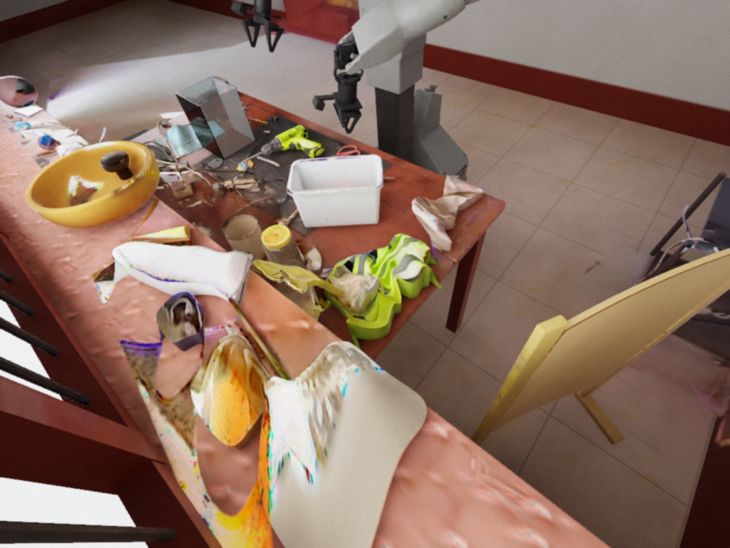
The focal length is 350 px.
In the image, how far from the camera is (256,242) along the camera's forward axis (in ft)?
2.990

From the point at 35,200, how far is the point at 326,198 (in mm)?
623

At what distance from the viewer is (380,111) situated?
1.454 m

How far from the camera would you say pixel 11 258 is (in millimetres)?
685

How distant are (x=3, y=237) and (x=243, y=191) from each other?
0.581 metres

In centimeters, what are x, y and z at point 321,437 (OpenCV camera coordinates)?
(-5.6, 20.7, 44.2)

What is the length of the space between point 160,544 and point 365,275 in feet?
1.910

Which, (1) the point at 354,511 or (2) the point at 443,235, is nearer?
(1) the point at 354,511

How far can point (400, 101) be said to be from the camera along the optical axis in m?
1.375

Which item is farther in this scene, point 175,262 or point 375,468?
point 175,262

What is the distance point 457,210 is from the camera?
0.976 m

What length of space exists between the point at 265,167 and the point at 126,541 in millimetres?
1094

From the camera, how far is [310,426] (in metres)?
0.451

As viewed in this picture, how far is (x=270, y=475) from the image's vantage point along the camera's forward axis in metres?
0.422

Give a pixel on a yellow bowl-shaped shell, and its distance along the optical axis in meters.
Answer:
[87,190], 0.842 meters

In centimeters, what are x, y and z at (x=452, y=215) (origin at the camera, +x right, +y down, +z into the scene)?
(23.8, -16.0, 95.2)

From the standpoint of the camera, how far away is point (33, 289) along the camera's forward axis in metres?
0.631

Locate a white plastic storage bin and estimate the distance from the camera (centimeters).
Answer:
(328, 191), 88.7 centimeters

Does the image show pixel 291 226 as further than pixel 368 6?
No
